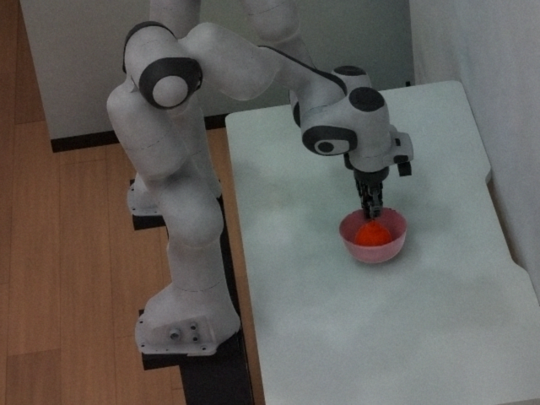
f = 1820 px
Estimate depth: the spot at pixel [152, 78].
Measured from the camera, the spot at pixel [152, 78] is 3.4 m away.
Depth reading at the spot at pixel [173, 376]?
The depth of the spot at pixel [173, 376] is 4.9 m.
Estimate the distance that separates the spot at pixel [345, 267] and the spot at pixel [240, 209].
The distance from the spot at pixel [345, 267] to the spot at pixel [240, 209] is 0.3 m.
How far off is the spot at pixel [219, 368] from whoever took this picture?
The spot at pixel [219, 368] is at a depth of 3.9 m.
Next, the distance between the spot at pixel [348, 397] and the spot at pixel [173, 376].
The distance of the spot at pixel [348, 397] from the spot at pixel [173, 376] is about 1.3 m.
